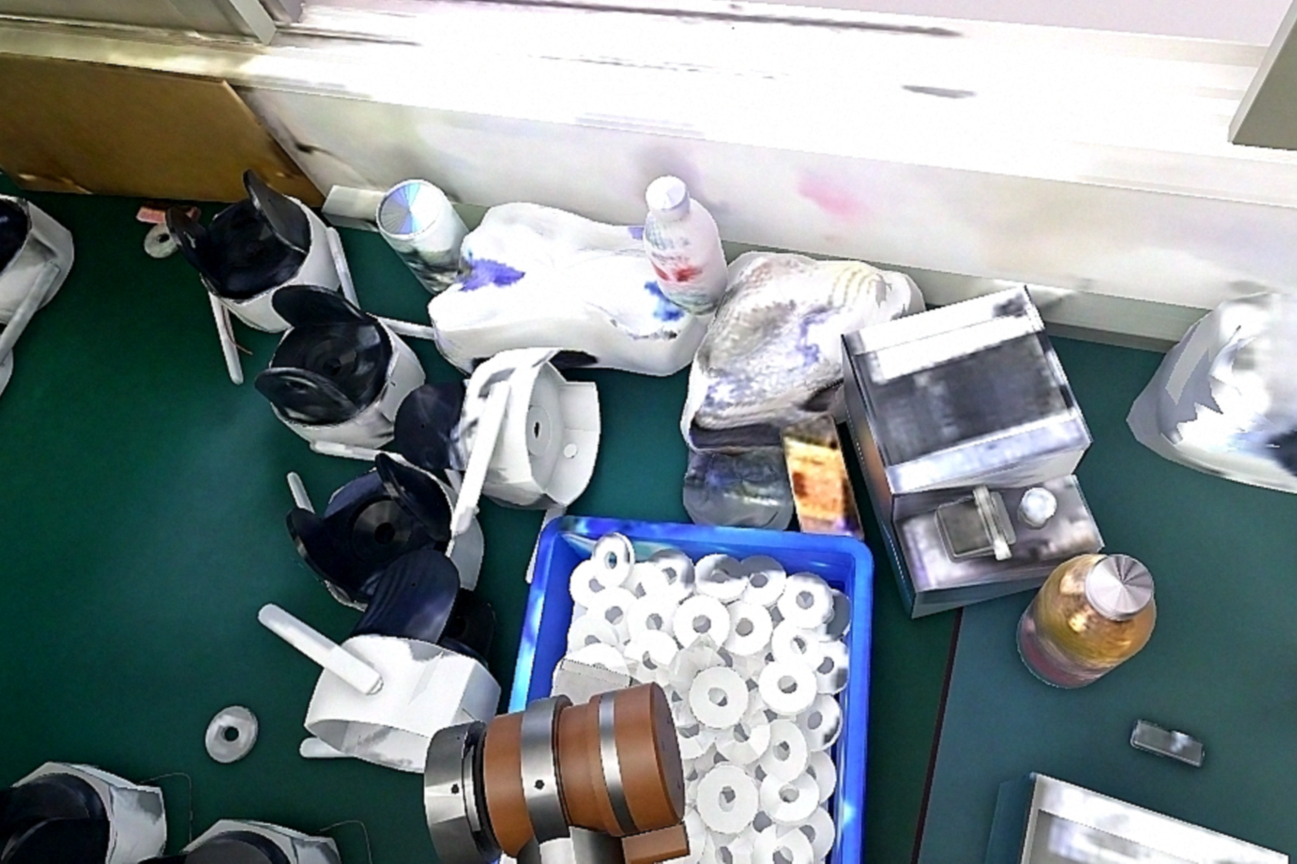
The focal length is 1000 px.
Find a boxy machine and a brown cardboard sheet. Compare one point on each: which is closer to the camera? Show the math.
Boxy machine: at (982, 411), depth ≈ 66.3 cm
Brown cardboard sheet: at (36, 130), depth ≈ 103.1 cm
Comparison: 66.3 < 103.1
Closer to the camera: boxy machine
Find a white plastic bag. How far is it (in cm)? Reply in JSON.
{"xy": [785, 313], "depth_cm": 80.7}
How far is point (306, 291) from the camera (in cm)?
83.2
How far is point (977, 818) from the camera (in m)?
0.703
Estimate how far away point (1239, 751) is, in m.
0.694
